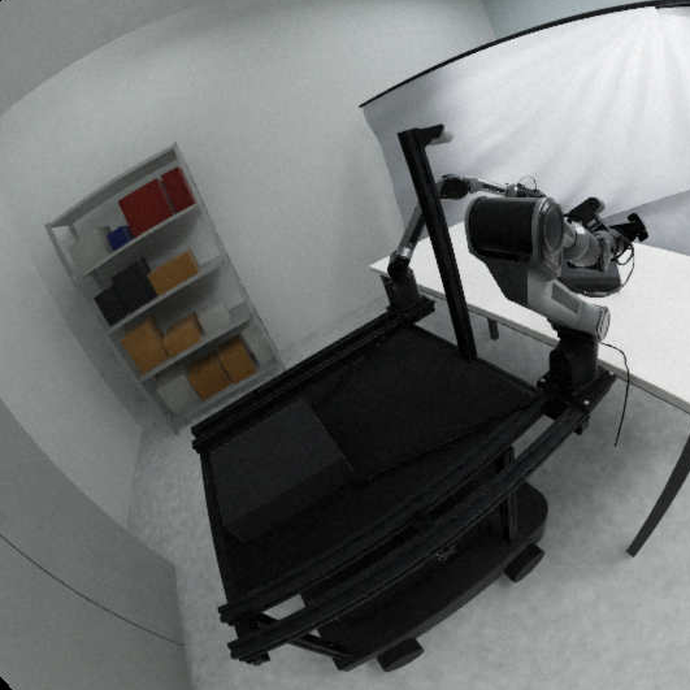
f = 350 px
Find the depth of the spot at x=322, y=515. Give it in centimeters. Answer: About 57.9cm from the camera.
I'd like the distance from the camera to the spot at x=478, y=448. Give it in centimeters. Answer: 54.3cm, roughly.
Camera-to-spot at x=556, y=512 range, in centimeters? Answer: 99.3cm or so.
How far back from the lens is the spot at x=620, y=552, in centimeters? Answer: Approximately 74.2cm.
So how far away from us is the spot at x=385, y=124 in this picture, in centimeters? Answer: Approximately 215.4cm.
The spot at x=332, y=673 — depth, in centimeters? Answer: Estimated at 80.0cm.
what depth is the spot at x=229, y=502 at
Give it in centimeters. Answer: It's 59.0cm away.
